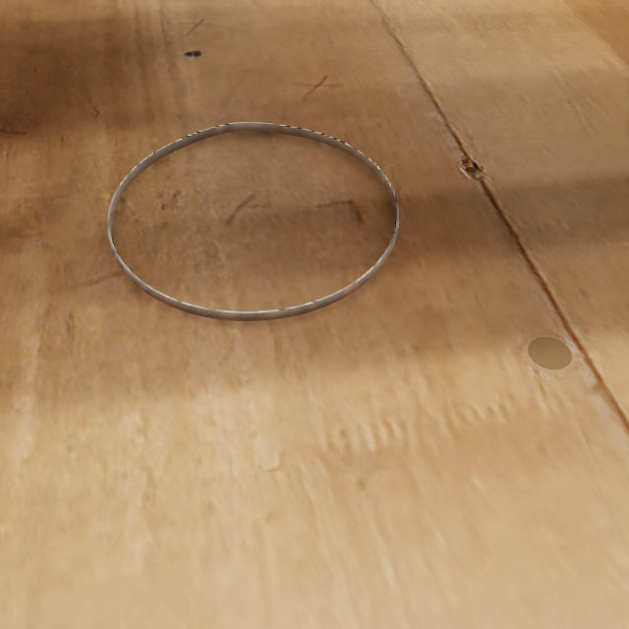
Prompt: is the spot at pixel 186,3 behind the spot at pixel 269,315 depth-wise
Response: yes

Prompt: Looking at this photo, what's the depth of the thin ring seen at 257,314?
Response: 15.5 cm

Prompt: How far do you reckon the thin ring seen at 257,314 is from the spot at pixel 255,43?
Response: 13.7 cm

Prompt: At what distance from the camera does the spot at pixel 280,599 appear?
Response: 11.5 cm

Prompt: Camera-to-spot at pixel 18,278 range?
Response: 16.5 cm

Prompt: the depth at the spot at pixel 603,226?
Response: 18.1 cm

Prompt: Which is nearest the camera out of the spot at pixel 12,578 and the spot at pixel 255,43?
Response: the spot at pixel 12,578

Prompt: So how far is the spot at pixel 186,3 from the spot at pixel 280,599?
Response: 23.7 cm

